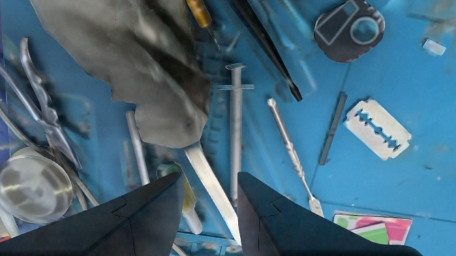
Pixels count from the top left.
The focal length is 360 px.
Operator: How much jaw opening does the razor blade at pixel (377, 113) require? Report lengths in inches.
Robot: 0.9
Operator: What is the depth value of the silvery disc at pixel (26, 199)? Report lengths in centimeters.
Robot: 20.6
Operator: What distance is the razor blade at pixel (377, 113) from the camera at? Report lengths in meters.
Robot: 0.201
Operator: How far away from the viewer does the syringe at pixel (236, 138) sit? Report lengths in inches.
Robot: 7.9
